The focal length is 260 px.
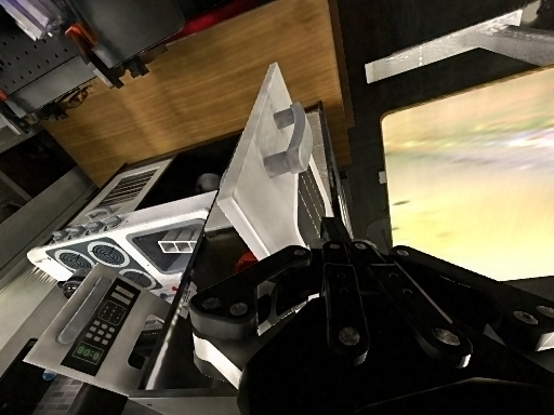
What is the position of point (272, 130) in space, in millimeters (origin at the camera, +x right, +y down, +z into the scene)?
(-4, -64, 212)

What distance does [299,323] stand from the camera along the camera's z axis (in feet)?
0.26

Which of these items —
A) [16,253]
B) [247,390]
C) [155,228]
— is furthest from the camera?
[16,253]

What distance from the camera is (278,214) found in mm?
170

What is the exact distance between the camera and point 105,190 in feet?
3.28

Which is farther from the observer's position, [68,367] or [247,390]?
[68,367]

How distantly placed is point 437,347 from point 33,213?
1.46 m

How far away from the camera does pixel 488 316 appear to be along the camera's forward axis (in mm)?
88

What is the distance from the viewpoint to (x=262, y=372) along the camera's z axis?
2.56 inches

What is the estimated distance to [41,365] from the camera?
0.32m

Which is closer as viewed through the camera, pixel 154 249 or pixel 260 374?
pixel 260 374

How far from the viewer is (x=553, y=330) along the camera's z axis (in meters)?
0.08

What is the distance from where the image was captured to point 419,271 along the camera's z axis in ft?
0.36

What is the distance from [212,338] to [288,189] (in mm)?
144

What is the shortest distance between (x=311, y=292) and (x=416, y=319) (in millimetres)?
53

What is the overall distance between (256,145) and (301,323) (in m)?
0.12

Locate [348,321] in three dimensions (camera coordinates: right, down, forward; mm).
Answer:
(20, 32, 72)
